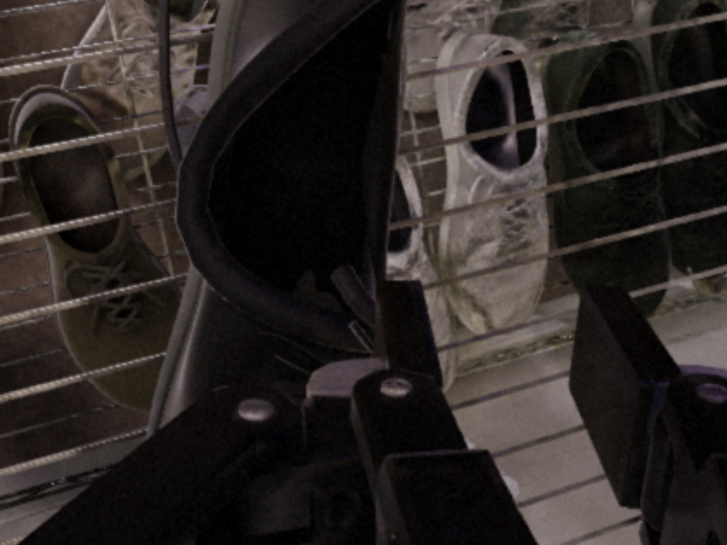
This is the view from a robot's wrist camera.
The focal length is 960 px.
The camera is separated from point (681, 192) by 918 mm.
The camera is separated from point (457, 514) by 93 mm.
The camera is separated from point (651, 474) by 132 mm.
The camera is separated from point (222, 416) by 117 mm.
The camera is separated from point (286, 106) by 340 mm.
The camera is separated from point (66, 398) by 962 mm.
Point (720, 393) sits 126 mm from the camera.
